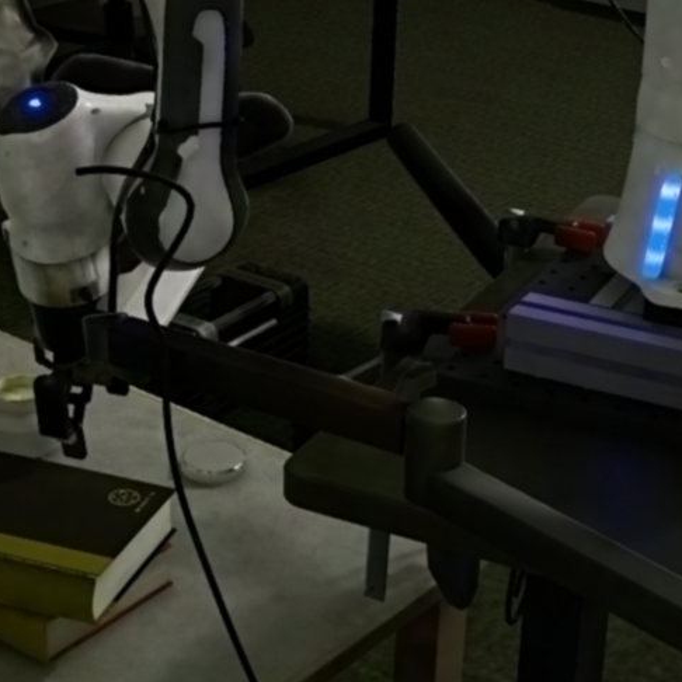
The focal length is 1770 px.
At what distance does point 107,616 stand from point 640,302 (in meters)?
0.535

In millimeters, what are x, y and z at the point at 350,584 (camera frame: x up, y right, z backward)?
(-215, 8, -1561)

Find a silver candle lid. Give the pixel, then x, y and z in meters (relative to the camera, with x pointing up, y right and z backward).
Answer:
(194, 466), at (-0.122, -0.142, -1.713)

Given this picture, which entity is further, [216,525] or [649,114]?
[216,525]

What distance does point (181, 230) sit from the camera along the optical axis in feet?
3.282

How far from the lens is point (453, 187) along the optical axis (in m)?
2.868

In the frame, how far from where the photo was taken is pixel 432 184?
2894mm

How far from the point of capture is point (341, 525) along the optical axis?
165.0 centimetres

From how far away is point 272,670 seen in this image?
56.80 inches

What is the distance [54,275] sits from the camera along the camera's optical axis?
1481 millimetres

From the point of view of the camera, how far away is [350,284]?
10.754ft

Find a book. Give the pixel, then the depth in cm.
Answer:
(11, 539), 144.4 cm

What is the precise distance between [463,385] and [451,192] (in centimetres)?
163.4

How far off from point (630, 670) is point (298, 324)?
91.0 centimetres

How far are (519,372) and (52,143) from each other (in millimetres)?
427

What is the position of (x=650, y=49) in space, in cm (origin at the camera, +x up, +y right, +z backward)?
(20.1, 21.3, -121.5)

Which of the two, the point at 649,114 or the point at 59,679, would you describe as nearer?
the point at 649,114

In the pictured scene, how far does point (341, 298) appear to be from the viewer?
3.219 m

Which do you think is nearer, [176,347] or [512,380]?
[176,347]
